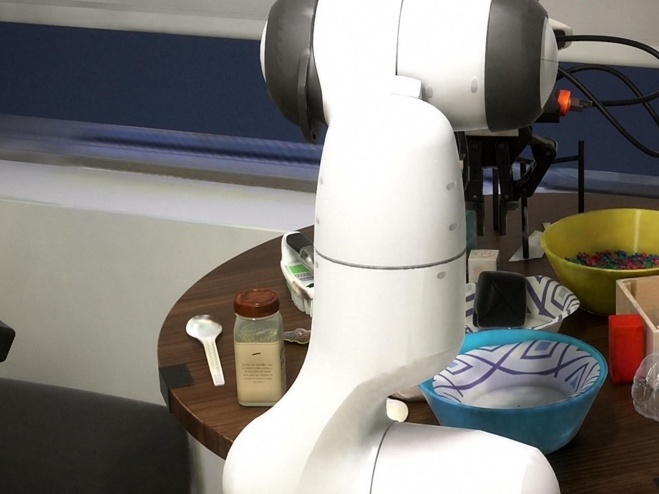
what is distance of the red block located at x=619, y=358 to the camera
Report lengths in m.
The depth is 2.11m.

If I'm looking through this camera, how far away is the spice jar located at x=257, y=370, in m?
Roughly 2.09m.

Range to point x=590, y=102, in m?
2.05m.

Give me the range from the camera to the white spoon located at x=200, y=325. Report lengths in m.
2.28m, roughly.

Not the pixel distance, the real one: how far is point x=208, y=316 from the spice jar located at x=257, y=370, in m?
Roughly 0.21m.

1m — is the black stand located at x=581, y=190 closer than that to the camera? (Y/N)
N.

